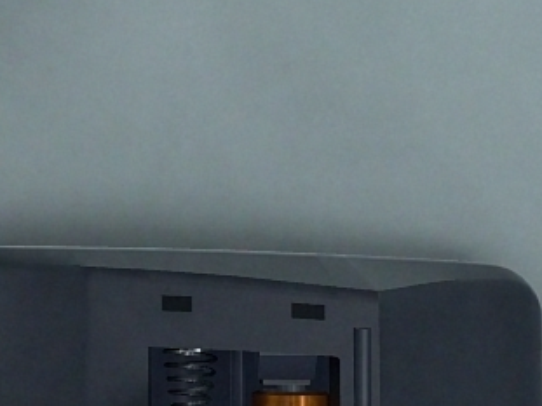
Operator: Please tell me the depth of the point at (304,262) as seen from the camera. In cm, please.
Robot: 13.7 cm
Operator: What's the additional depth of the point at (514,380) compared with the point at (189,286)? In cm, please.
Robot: 2.5 cm
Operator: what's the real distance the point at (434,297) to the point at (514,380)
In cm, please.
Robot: 2.2 cm
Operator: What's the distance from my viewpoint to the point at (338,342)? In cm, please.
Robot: 12.6 cm
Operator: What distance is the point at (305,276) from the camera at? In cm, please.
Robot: 13.0 cm
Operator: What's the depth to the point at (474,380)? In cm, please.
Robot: 14.5 cm
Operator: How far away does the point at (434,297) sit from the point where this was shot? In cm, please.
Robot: 13.9 cm
